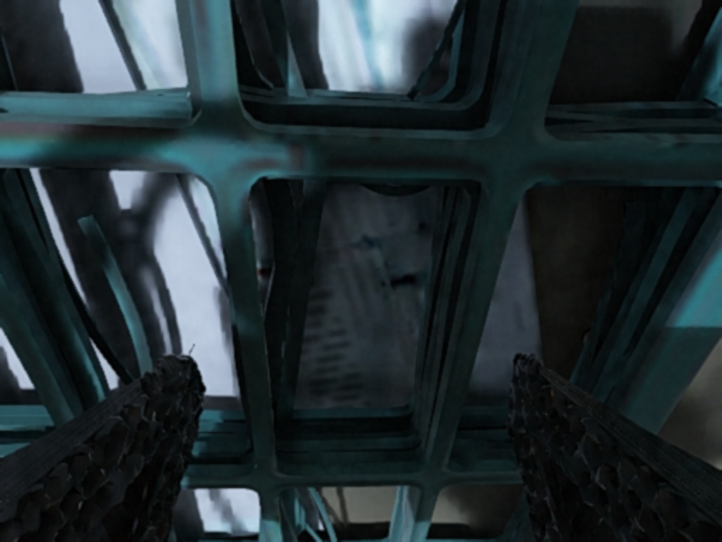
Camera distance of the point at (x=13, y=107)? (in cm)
6.7 cm

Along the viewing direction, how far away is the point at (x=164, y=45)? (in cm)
8.0 cm

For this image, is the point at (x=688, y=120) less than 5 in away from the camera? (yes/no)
yes

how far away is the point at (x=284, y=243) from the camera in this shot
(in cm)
8.9 cm

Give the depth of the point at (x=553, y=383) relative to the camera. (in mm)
81 mm

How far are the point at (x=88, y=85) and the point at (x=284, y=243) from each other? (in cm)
4.8 cm

